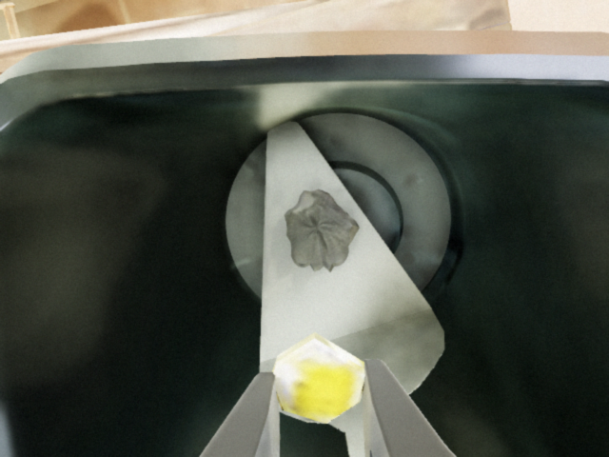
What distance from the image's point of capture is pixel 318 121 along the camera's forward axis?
264 millimetres

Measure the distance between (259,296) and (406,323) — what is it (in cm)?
9.0

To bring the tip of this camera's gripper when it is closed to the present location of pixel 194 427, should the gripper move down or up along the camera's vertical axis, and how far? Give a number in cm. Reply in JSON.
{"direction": "down", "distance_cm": 4.2}

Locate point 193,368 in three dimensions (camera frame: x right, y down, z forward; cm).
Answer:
(-4.1, 5.2, 24.3)

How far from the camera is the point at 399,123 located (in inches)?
10.26

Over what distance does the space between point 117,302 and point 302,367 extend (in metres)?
0.106

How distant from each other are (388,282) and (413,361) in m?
0.034

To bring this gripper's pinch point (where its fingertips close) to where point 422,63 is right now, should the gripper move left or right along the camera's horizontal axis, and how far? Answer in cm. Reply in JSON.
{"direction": "right", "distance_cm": 1.9}

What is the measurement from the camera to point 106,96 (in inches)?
5.29

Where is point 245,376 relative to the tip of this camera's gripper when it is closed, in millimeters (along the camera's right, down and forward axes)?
(-26, 29, 143)

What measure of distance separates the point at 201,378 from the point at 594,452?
135 millimetres

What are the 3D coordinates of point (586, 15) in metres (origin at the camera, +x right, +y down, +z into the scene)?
(0.488, -0.368, 1.137)

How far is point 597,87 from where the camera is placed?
131mm

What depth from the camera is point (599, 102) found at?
142mm

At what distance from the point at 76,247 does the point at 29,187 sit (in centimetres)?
2.6

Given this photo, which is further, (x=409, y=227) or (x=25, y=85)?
(x=409, y=227)

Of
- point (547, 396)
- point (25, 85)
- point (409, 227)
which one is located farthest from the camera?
point (409, 227)

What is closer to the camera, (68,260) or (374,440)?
(374,440)

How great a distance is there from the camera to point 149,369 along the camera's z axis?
0.718 feet

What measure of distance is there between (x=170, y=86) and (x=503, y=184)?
128 millimetres

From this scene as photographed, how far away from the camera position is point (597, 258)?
0.174 m

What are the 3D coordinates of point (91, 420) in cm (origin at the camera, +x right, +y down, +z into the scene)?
(-6.1, 5.5, 18.8)

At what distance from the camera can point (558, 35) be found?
0.135m

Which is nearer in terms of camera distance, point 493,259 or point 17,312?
point 17,312

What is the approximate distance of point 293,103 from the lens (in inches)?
7.31

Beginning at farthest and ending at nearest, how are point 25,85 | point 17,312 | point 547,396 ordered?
point 547,396
point 17,312
point 25,85

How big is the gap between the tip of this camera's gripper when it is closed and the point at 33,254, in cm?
8.3
